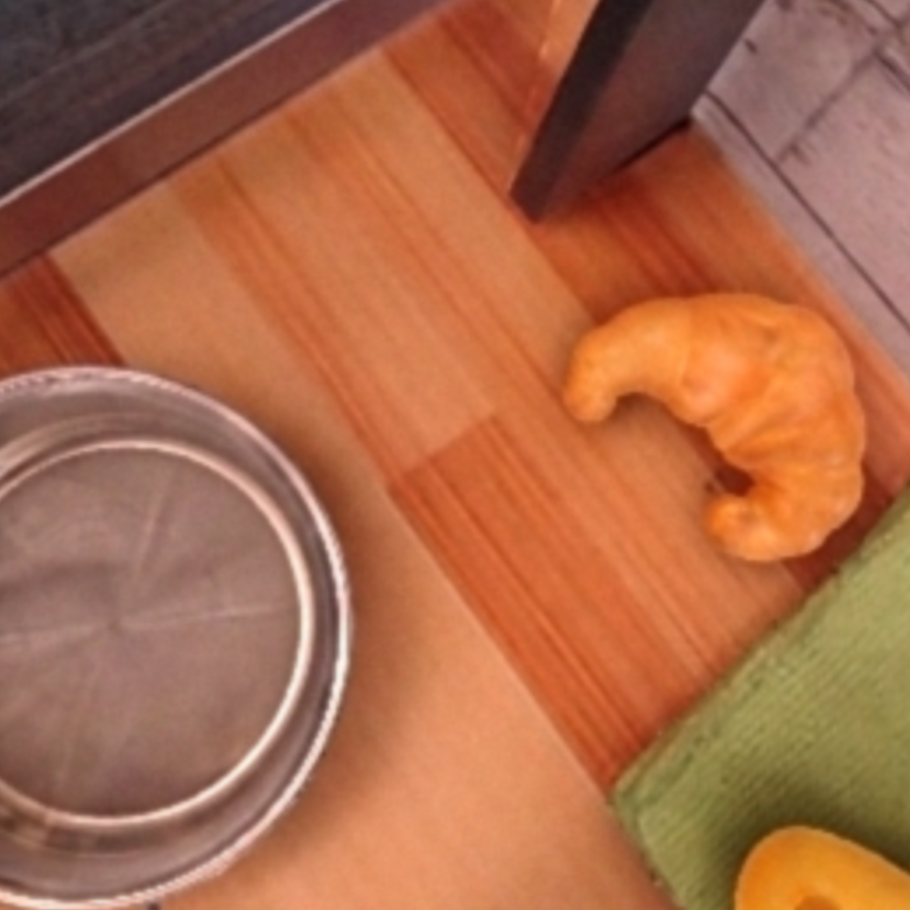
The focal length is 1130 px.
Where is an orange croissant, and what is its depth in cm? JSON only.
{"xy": [761, 411], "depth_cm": 22.6}
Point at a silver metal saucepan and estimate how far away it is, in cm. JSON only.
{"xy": [8, 614], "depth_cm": 23.4}
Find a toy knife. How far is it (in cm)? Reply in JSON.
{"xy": [869, 904], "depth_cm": 20.2}
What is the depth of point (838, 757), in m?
0.226
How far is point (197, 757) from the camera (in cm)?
22.9
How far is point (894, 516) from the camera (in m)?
0.241
